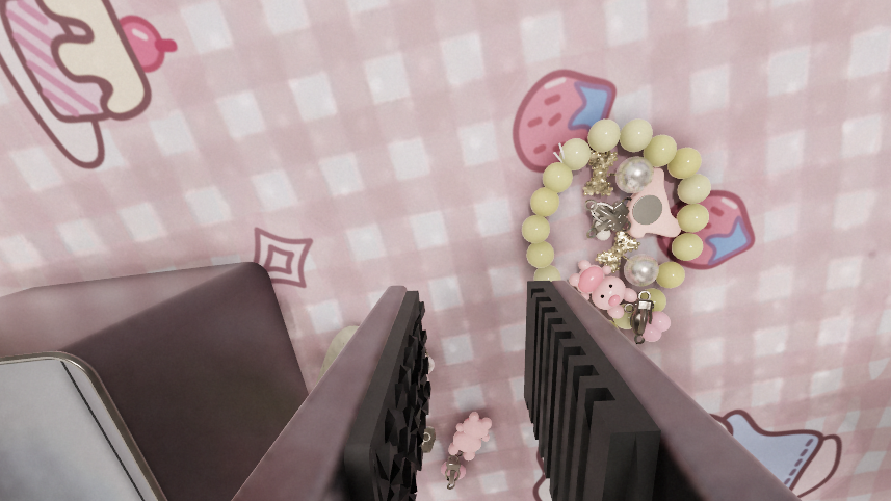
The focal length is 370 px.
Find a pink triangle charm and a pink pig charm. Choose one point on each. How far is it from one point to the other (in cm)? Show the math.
Pink triangle charm: pixel (649, 201), depth ≈ 12.4 cm
Pink pig charm: pixel (611, 293), depth ≈ 12.8 cm
Gap in the image plane ≈ 3.3 cm
Depth gap = 12.8 - 12.4 = 0.4 cm
Total distance = √(gap in the image plane² + depth gap²) = √(3.3² + 0.4²) = 3.3 cm
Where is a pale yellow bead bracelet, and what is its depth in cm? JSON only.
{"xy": [607, 138], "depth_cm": 11.3}
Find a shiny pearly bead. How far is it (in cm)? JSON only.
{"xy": [634, 168], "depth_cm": 11.5}
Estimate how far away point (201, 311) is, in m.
0.103
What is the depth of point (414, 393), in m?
0.049
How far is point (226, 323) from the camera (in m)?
0.112
